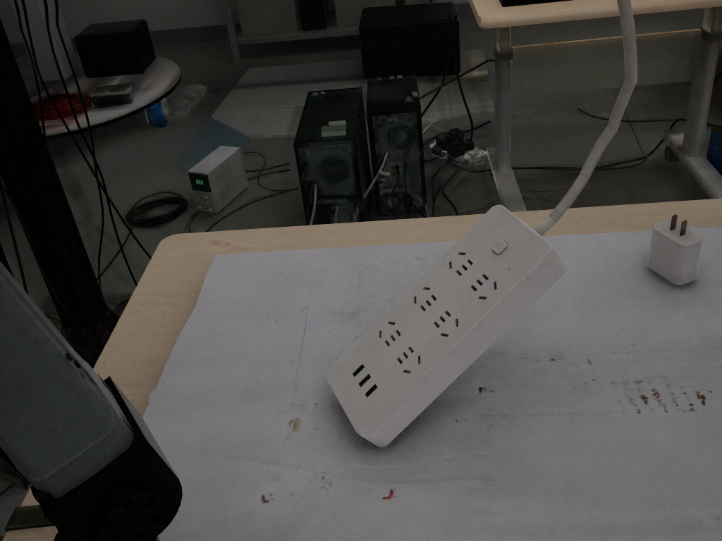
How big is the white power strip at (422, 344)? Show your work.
Actual size ≈ 23.2 cm
Endpoints: (348, 418), (551, 217)
Size in the image = √((551 - 348)² + (418 - 217)²) = 286 px
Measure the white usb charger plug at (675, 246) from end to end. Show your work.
Actual size ≈ 5.8 cm
Endpoints: (669, 280), (679, 224)
Size in the image = √((679 - 669)² + (280 - 224)²) = 57 px
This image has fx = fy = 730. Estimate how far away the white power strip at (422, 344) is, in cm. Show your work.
Depth = focal length · actual size / size in the image = 730 · 23.2 / 286 = 59.2 cm
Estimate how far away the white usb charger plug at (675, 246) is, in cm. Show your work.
Depth = focal length · actual size / size in the image = 730 · 5.8 / 57 = 74.3 cm
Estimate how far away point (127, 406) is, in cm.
42.1
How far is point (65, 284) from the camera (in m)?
1.710
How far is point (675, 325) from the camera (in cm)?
68.9
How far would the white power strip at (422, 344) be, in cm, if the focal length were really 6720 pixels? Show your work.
Depth = focal length · actual size / size in the image = 6720 · 23.2 / 286 = 545.1 cm
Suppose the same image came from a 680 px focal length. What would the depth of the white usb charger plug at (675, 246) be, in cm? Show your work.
Depth = focal length · actual size / size in the image = 680 · 5.8 / 57 = 69.2 cm
